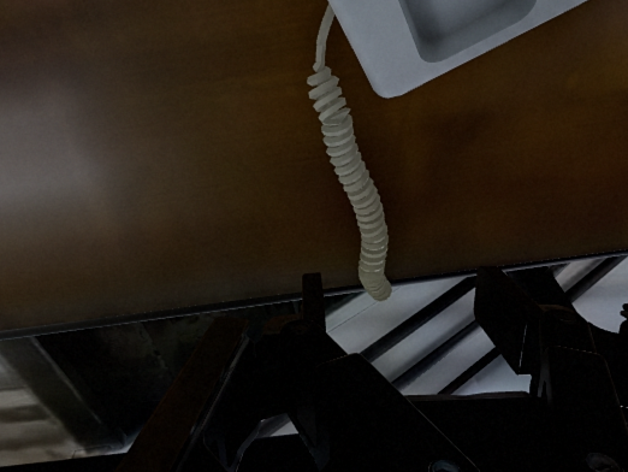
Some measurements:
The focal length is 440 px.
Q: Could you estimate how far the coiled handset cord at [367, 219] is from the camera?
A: ~20.4 cm
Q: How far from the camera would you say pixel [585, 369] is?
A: ~9.6 cm
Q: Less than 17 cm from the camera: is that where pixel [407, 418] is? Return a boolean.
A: True
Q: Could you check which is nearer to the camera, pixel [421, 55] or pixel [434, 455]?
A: Pixel [434, 455]
